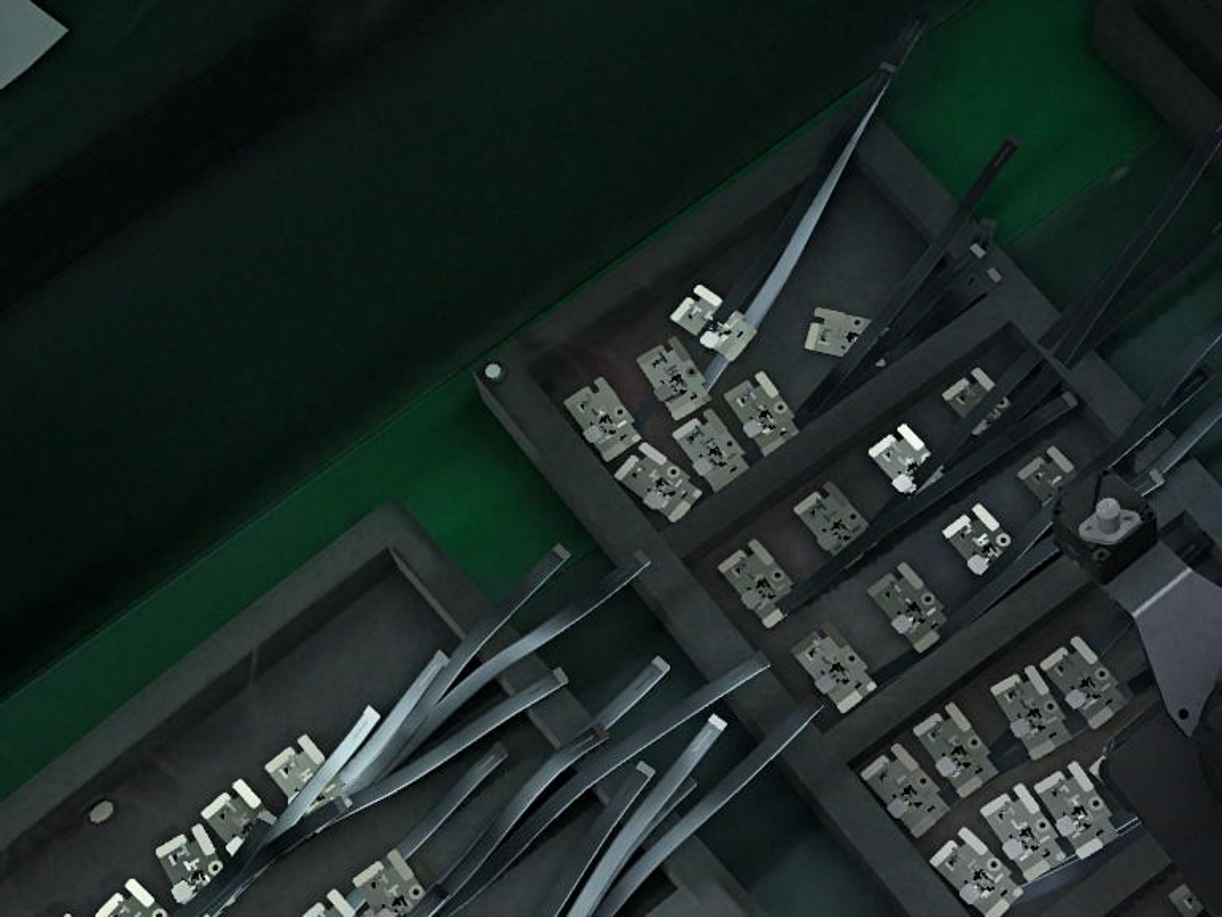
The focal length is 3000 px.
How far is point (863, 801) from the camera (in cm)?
123.3
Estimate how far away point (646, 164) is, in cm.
140.8
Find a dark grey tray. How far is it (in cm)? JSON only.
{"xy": [848, 269], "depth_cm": 135.0}
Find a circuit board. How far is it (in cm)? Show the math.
Pixel: (1055, 792)
Endpoints: (1069, 780), (1110, 842)
Size in the image = sqrt((1110 - 1069)^2 + (842 - 780)^2) = 74 px
Physical size: about 3.1 cm
Depth = focal length * physical size / size in the image = 3000 * 3.1 / 74 = 125.7 cm
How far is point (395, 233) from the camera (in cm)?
141.1
